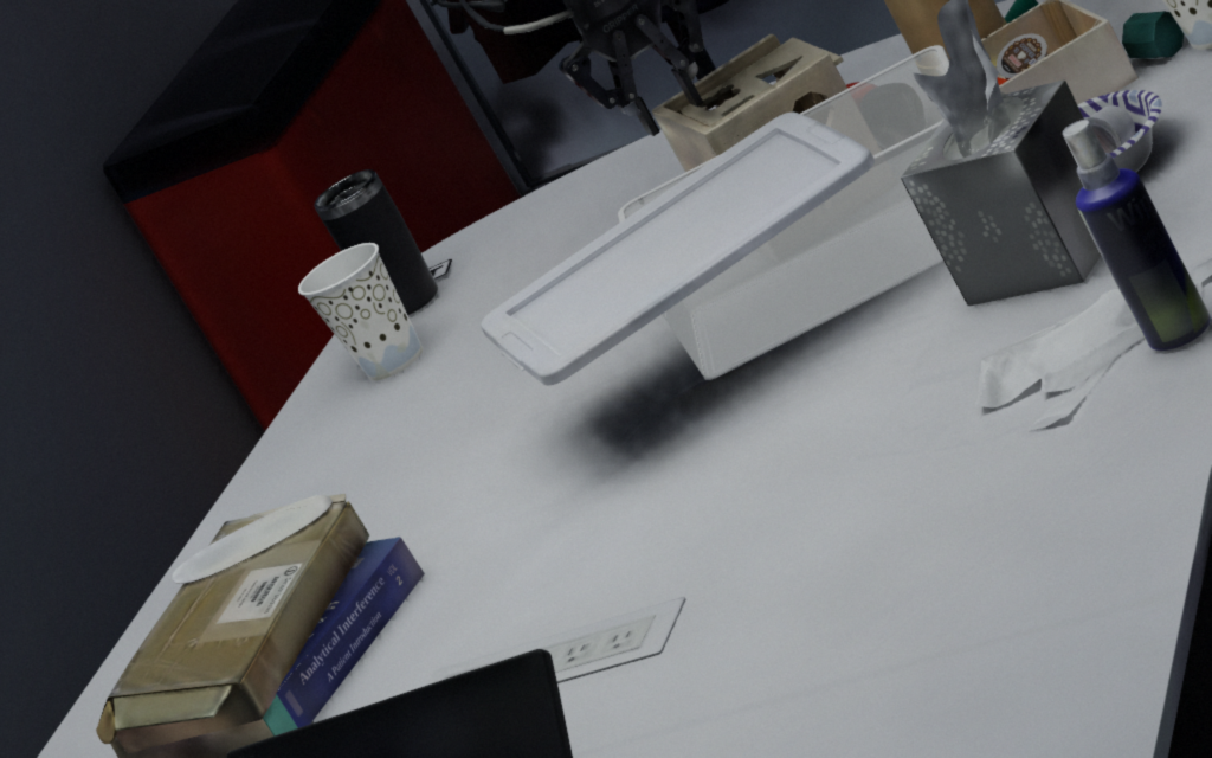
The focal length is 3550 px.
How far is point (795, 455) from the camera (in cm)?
284.8
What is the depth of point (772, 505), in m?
2.791
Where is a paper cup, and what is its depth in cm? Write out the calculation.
Location: (386, 328)
Opposite edges: (331, 255), (391, 375)
Apparent size = sqrt((391 - 331)**2 + (375 - 255)**2) = 134 px
Real size ~ 13.5 cm
Depth = focal length * real size / apparent size = 3550 * 13.5 / 134 = 357.6 cm
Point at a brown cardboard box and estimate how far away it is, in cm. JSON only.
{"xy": [210, 648], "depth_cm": 286.1}
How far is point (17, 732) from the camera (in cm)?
450.7
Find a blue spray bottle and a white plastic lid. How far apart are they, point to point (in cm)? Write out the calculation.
Blue spray bottle: at (1140, 265), depth ~ 264.2 cm
White plastic lid: at (629, 274), depth ~ 302.3 cm
Difference in the image plane ~ 37.8 cm
Depth difference = 302.3 - 264.2 = 38.1 cm
Distance = sqrt(difference in the image plane**2 + depth difference**2) = sqrt(37.8**2 + 38.1**2) = 53.7 cm
